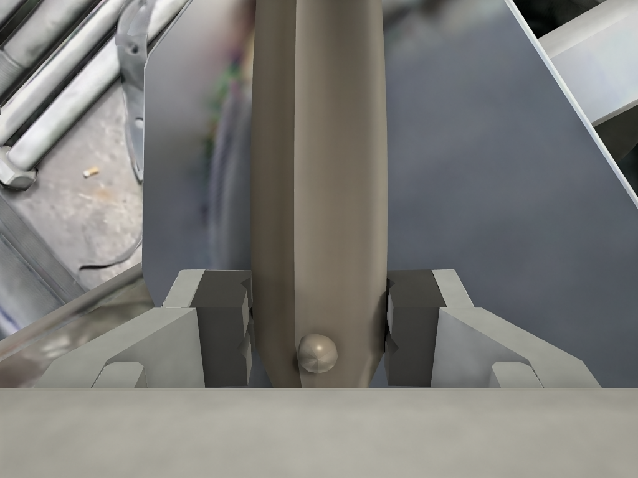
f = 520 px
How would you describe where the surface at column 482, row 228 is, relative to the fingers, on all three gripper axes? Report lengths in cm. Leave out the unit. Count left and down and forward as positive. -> (-4.5, -0.2, +3.3)
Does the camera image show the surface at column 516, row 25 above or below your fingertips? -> above
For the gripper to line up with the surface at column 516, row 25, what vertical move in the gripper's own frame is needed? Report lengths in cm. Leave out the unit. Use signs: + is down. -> -5.3
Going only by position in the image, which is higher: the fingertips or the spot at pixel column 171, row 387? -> the fingertips
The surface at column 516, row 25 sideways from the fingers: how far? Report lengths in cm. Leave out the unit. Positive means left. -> -4.7
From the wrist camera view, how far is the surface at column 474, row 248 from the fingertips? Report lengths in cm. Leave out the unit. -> 5.4
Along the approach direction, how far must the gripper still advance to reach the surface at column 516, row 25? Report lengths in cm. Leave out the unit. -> 3.7
